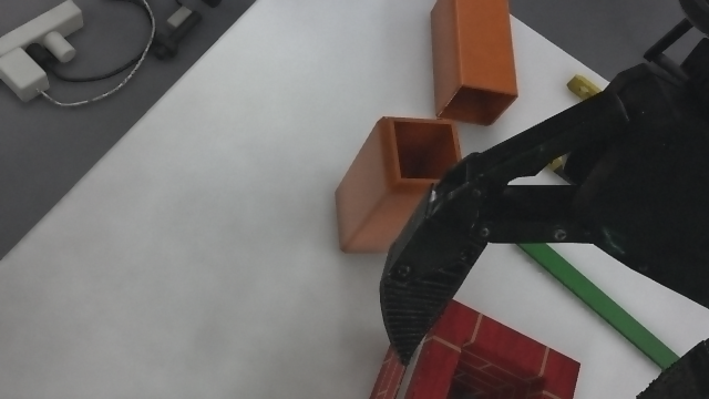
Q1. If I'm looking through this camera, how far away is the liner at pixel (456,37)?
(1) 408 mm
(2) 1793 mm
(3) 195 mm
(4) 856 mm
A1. 1

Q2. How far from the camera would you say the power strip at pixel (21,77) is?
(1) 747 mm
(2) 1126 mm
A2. 2

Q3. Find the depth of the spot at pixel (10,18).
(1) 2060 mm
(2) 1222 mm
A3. 2

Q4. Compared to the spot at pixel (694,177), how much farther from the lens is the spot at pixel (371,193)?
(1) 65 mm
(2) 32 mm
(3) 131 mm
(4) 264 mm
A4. 3

